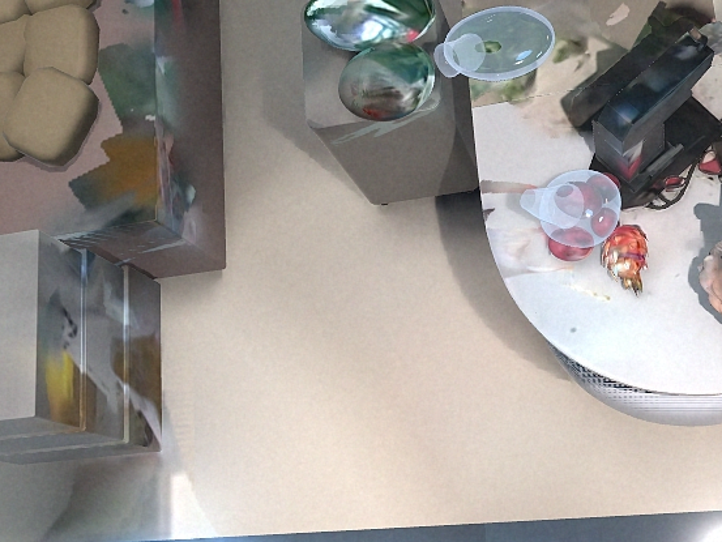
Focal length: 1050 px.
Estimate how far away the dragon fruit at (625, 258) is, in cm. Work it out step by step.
True span ≈ 14.6 cm
Endpoints: (625, 224), (625, 284)
Apparent span = 284 − 224 = 60 px
Distance from the camera = focal length × true span / apparent span = 1050 × 14.6 / 60 = 255.5 cm
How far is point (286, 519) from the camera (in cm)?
353.9
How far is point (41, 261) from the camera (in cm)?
314.6
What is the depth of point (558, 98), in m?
2.759
